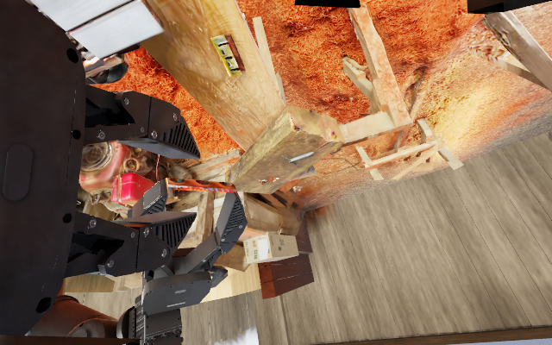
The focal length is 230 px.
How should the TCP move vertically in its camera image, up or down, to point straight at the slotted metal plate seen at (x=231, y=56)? Shift up, then it points at the slotted metal plate seen at (x=231, y=56).
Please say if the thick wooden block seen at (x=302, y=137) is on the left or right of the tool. Right, no doubt.
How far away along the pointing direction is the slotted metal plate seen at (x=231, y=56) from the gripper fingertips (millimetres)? 180 mm in the pointing direction.
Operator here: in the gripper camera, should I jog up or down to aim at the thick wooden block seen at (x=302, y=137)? Up in the wrist-cam view.
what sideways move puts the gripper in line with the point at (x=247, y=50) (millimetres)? For the point at (x=247, y=50): 23 mm right.
